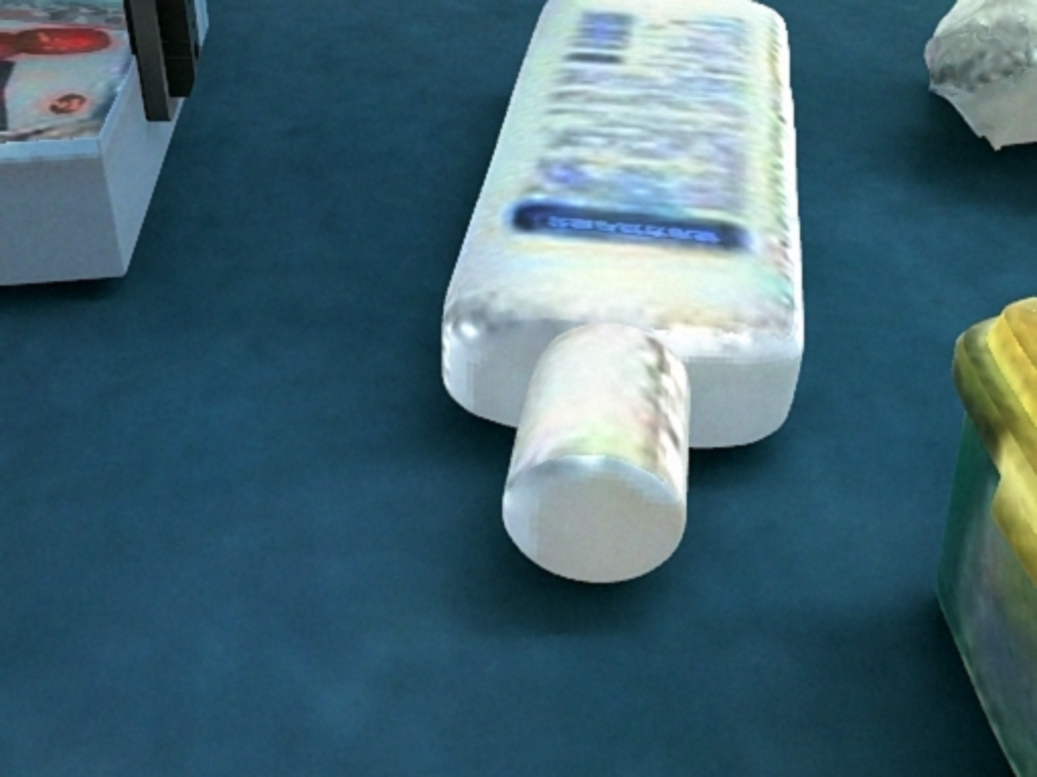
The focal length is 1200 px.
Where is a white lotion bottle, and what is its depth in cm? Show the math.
Pixel: (622, 175)
Edge pixels: (469, 223), (797, 223)
Span in the image = 797 − 469 = 328 px
Actual span ≈ 6.9 cm
Depth = focal length × actual span / span in the image = 1200 × 6.9 / 328 = 25.2 cm
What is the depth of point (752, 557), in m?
0.22
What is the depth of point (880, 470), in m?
0.24
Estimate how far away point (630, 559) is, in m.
0.20
